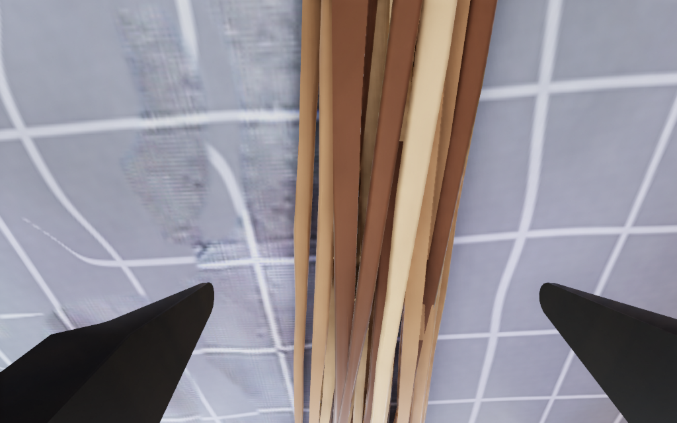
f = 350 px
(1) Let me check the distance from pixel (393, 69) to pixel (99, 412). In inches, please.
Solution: 2.8
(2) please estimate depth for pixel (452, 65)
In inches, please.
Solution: 2.8
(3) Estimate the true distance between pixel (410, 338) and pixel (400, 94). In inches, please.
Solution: 3.0
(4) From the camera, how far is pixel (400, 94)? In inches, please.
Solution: 2.7
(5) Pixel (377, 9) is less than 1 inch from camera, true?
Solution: no
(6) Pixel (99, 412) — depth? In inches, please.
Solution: 1.8
